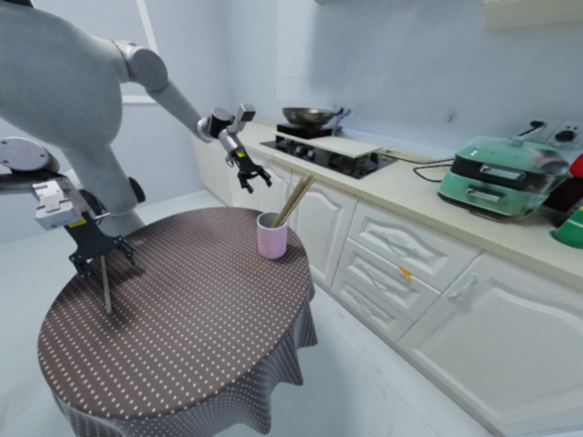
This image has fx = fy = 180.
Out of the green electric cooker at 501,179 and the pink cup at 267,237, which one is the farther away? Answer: the green electric cooker
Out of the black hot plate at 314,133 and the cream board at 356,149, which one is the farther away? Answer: the black hot plate
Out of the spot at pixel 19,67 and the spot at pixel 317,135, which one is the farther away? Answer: the spot at pixel 317,135
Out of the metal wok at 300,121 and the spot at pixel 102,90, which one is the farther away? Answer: the metal wok at 300,121
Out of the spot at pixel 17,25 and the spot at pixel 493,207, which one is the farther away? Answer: the spot at pixel 493,207
